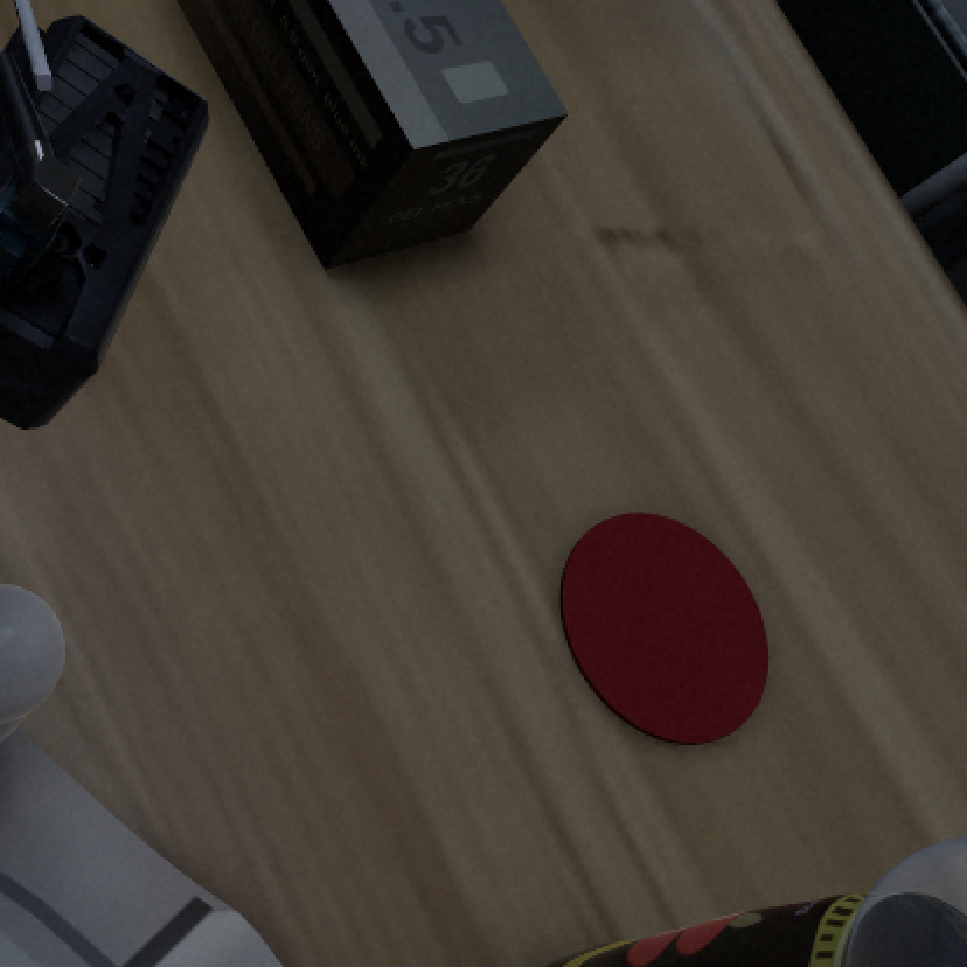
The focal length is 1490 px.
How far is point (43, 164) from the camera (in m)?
0.221
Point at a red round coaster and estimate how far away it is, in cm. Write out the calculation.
Position in the image: (690, 650)
Opposite edges: (576, 541), (749, 714)
Size in the image = sqrt((749 - 576)^2 + (714 - 541)^2) = 245 px
Actual size ≈ 9.1 cm
Depth = focal length * actual size / size in the image = 1490 * 9.1 / 245 = 55.3 cm
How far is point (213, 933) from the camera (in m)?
0.428
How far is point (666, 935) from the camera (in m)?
0.422
